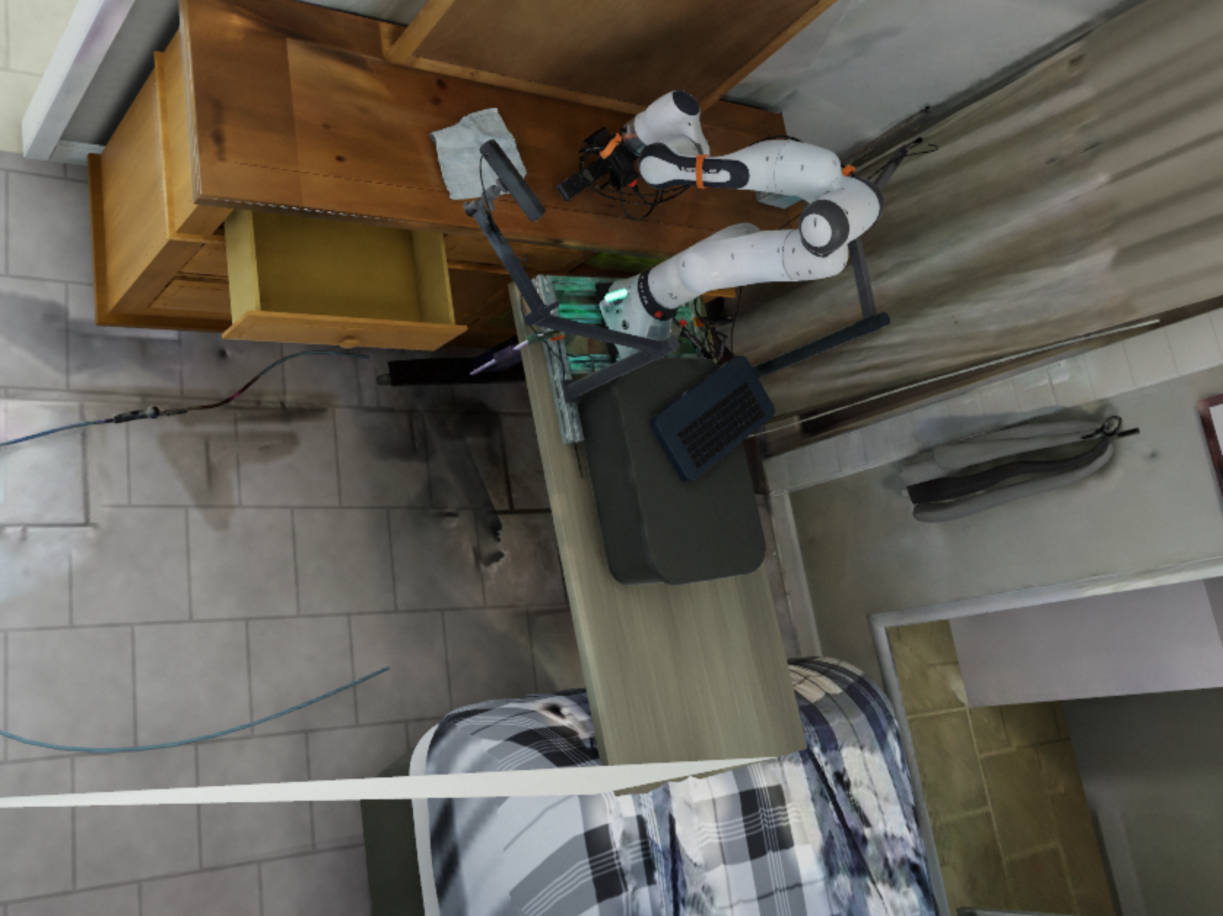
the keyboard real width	0.2 meters
